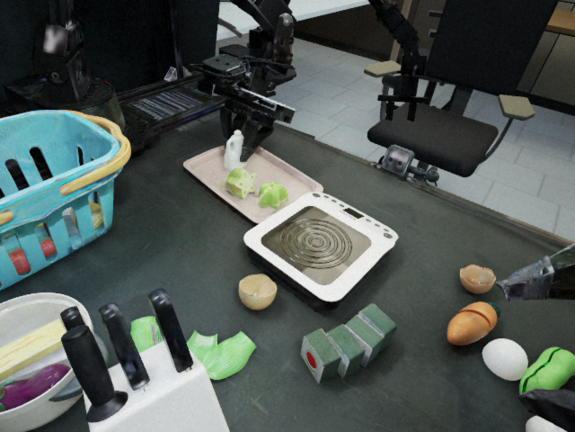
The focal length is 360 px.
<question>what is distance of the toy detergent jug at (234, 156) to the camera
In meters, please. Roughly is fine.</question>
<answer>~0.63 m</answer>
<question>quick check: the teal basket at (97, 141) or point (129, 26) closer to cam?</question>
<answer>The teal basket at (97, 141)</answer>
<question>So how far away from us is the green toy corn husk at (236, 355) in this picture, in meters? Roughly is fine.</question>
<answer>~0.38 m</answer>
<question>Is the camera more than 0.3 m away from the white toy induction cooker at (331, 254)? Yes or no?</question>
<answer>Yes</answer>
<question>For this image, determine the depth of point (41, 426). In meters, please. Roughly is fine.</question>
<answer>~0.32 m</answer>
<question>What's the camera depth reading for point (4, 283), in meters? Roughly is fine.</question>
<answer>~0.42 m</answer>
